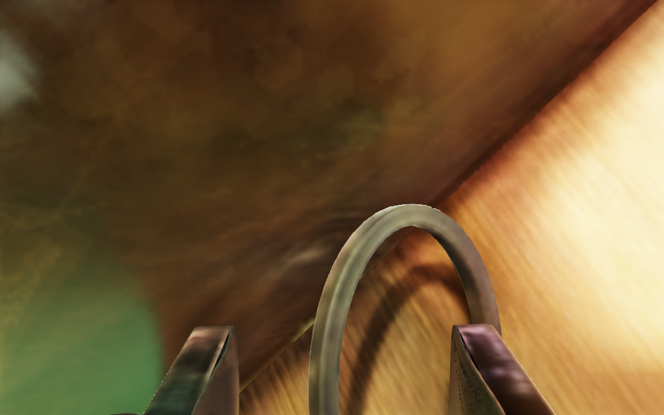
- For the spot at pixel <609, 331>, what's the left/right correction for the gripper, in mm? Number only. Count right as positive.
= 48
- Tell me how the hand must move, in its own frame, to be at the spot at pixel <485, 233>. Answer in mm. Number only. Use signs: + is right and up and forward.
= [30, 18, 28]
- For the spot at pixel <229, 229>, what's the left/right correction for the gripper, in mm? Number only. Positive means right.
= -21
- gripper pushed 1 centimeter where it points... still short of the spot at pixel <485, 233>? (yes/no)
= Yes
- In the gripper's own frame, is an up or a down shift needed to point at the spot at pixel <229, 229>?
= up
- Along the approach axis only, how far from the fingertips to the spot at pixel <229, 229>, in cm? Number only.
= 1.0
